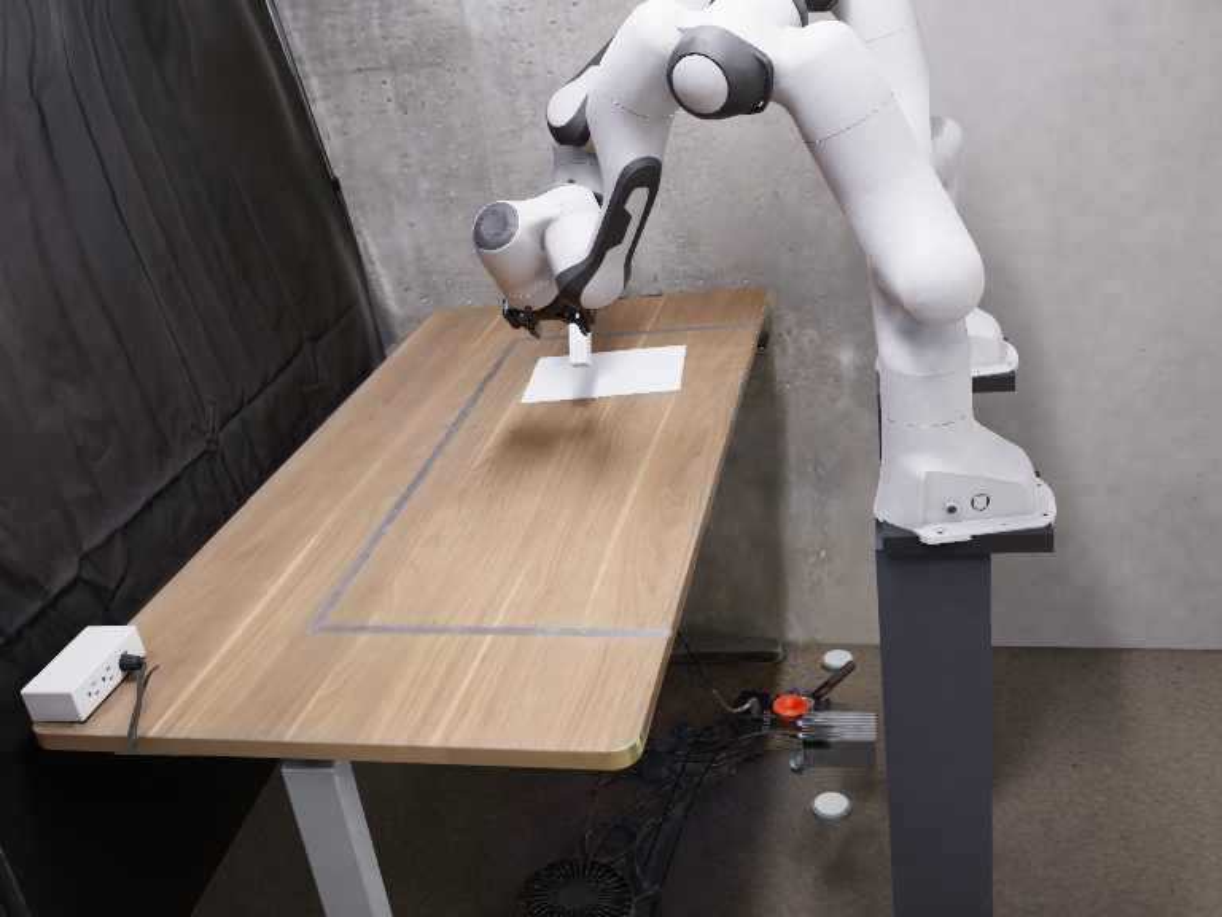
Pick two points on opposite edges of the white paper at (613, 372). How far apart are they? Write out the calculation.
True span ≈ 27.9 cm
Opposite edges: (530, 380), (682, 367)
Span in pixels = √((682 − 530)² + (380 − 367)²) = 153 px
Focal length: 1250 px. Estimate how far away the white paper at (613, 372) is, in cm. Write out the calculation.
Distance = focal length × true span / span in pixels = 1250 × 27.9 / 153 = 227.9 cm
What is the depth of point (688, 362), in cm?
225.9
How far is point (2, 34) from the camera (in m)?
1.658
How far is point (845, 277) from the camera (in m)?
2.536
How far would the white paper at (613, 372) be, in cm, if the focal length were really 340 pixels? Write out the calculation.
Distance = focal length × true span / span in pixels = 340 × 27.9 / 153 = 62.0 cm
